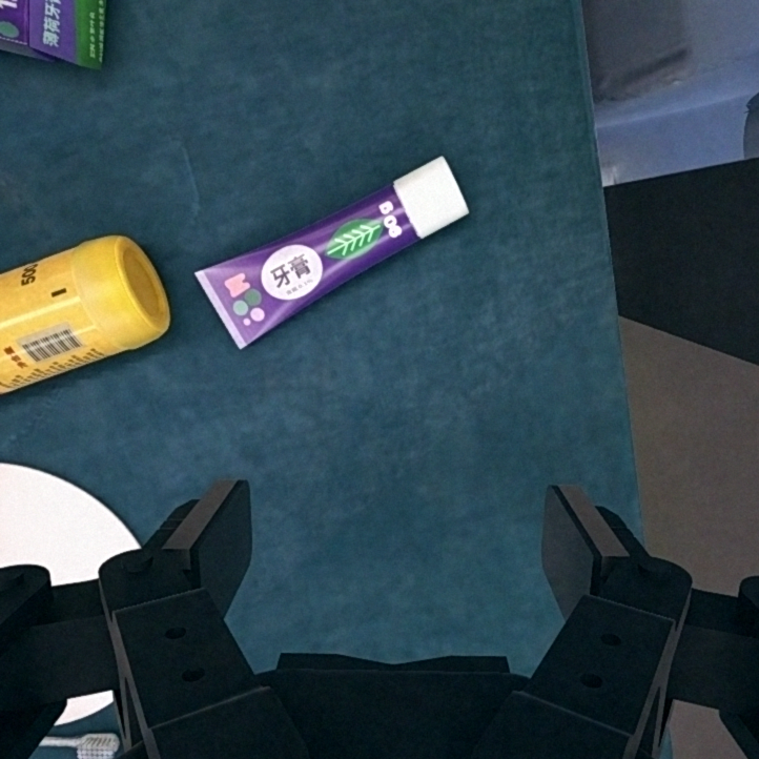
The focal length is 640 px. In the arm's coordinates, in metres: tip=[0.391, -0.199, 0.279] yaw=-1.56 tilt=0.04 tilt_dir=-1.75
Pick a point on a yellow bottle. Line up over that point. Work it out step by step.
Yellow bottle: at (96, 277)
Where the gripper would land: (385, 339)
Gap right in the picture ≈ -0.151 m
Gap up in the picture ≈ 0.041 m
Picture right, in the arm's axes = (cos(yaw), sin(yaw)) = (cos(-1.56), sin(-1.56)) = (0.011, -1.000)
Picture up, in the arm's axes = (-sin(yaw), cos(yaw)) = (1.000, 0.011)
Move = gap right × picture right + gap up × picture up = -0.151 × (0.011, -1.000) + 0.041 × (1.000, 0.011) = (0.039, 0.151) m
Target = tip + move = (0.391, -0.199) + (0.039, 0.151) = (0.430, -0.048) m
Distance to move = √(0.039² + 0.151²) = 0.156 m
Lined up already (within 0.02 m)? 0.156 ≥ 0.02, so no
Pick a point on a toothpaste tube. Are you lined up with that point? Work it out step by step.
Toothpaste tube: at (373, 224)
Where the gripper would land: (385, 339)
Gap right in the picture ≈ -0.008 m
Gap up in the picture ≈ 0.070 m
Picture right, in the arm's axes = (cos(yaw), sin(yaw)) = (cos(-1.56), sin(-1.56)) = (0.011, -1.000)
Picture up, in the arm's axes = (-sin(yaw), cos(yaw)) = (1.000, 0.011)
Move = gap right × picture right + gap up × picture up = -0.008 × (0.011, -1.000) + 0.070 × (1.000, 0.011) = (0.070, 0.009) m
Target = tip + move = (0.391, -0.199) + (0.070, 0.009) = (0.461, -0.190) m
Distance to move = √(0.070² + 0.009²) = 0.071 m
Lined up (within 0.02 m)? 0.071 ≥ 0.02, so no
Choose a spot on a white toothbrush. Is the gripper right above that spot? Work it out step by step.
White toothbrush: at (91, 750)
Where the gripper would land: (385, 339)
Gap right in the picture ≈ -0.207 m
Gap up in the picture ≈ -0.297 m
Picture right, in the arm's axes = (cos(yaw), sin(yaw)) = (cos(-1.56), sin(-1.56)) = (0.011, -1.000)
Picture up, in the arm's axes = (-sin(yaw), cos(yaw)) = (1.000, 0.011)
Move = gap right × picture right + gap up × picture up = -0.207 × (0.011, -1.000) + (-0.297) × (1.000, 0.011) = (-0.299, 0.204) m
Target = tip + move = (0.391, -0.199) + (-0.299, 0.204) = (0.092, 0.005) m
Distance to move = √((-0.299)² + 0.204²) = 0.362 m
Lined up (within 0.02 m)? 0.362 ≥ 0.02, so no
